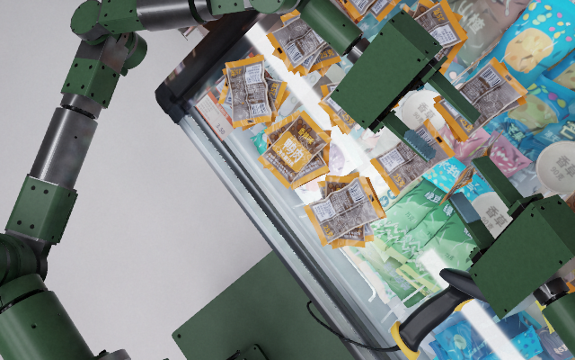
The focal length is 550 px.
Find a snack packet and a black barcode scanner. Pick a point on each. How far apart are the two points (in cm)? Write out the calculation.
Snack packet: at (360, 205), depth ≈ 89.0 cm
Black barcode scanner: at (462, 282), depth ≈ 81.3 cm
Difference in the image plane ≈ 17.7 cm
Depth difference = 89.0 − 81.3 = 7.7 cm
Straight-line distance = √(difference in the image plane² + depth difference²) = √(17.7² + 7.7²) = 19.3 cm
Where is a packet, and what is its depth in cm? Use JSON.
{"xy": [280, 85], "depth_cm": 95.4}
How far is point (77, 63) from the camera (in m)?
0.866
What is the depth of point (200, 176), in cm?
187.9
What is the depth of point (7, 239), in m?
0.761
